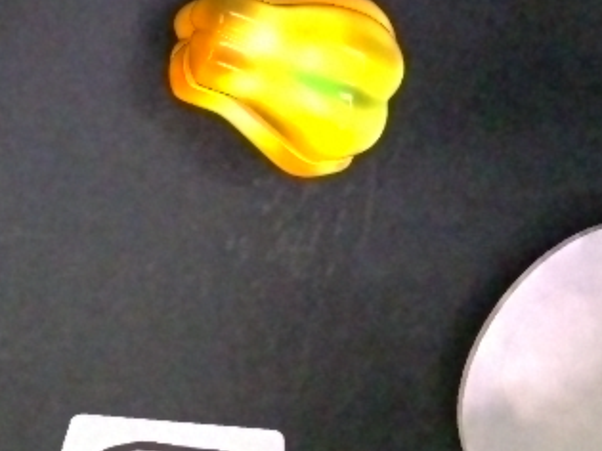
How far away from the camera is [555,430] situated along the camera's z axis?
40.7cm

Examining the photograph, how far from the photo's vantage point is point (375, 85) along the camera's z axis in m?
0.246

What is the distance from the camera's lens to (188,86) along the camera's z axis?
0.798 ft

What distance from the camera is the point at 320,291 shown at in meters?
0.325

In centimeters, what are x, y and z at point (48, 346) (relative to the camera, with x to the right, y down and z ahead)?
(-7.8, 3.7, 28.1)

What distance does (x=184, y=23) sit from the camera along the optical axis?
0.830 feet

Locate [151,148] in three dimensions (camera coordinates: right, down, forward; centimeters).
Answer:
(-4.4, -2.3, 27.4)

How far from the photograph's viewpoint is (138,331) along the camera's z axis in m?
0.295

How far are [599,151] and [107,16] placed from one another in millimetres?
200

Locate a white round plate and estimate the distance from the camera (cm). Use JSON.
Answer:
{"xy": [557, 339], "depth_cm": 38.9}

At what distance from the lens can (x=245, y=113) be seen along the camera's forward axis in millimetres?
249

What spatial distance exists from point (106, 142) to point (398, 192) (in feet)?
0.353

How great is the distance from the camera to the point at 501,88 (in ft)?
1.084
